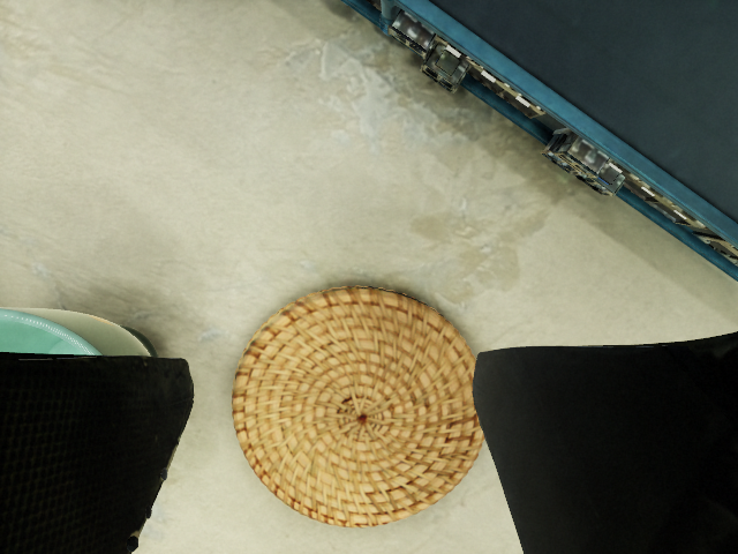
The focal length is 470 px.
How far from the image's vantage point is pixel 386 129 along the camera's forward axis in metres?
0.185

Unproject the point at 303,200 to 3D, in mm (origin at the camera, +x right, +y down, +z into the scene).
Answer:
(-26, -31, 191)

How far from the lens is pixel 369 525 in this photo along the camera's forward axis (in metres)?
0.209

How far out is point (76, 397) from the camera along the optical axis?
69mm

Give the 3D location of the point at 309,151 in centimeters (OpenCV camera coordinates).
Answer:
(-2.4, -5.0, 18.7)

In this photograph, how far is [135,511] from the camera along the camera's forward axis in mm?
85

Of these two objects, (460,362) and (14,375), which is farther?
(460,362)

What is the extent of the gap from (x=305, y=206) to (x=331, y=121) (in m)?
0.035

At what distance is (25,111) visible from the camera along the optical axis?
0.614 feet

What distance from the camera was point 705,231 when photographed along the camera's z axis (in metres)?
0.173

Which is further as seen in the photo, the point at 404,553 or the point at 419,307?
the point at 404,553

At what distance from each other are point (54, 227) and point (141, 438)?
0.484 ft

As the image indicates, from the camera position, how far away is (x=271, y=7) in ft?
0.584

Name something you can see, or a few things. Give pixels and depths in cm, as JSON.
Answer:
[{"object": "brown woven coaster", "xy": [337, 451], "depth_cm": 20.3}]

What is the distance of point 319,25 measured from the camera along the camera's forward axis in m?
0.179

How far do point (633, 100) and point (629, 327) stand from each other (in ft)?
0.322

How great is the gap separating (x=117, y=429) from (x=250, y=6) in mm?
162

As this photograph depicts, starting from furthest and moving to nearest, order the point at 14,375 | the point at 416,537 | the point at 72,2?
the point at 416,537 → the point at 72,2 → the point at 14,375
